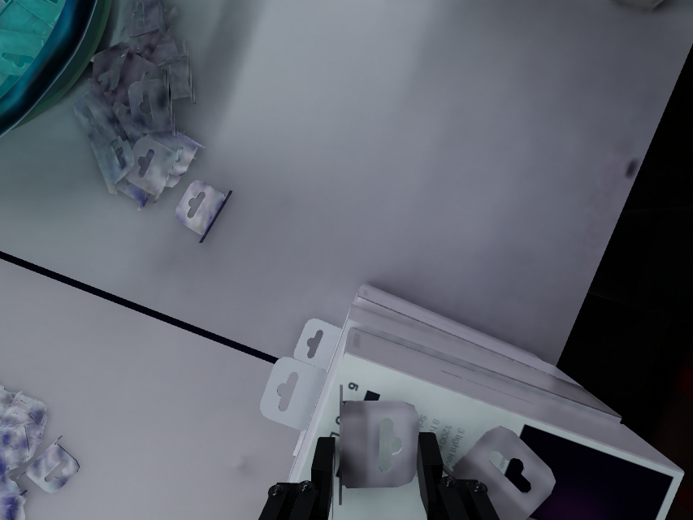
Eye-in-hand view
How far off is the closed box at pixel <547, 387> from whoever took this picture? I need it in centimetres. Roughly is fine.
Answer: 26 cm.
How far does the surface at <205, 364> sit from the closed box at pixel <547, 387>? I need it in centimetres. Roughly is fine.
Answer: 28 cm.
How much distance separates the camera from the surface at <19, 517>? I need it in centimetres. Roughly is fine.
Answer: 42 cm.
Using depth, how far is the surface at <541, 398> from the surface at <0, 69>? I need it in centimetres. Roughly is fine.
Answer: 47 cm.
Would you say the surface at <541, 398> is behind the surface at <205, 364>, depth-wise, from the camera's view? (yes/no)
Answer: No.
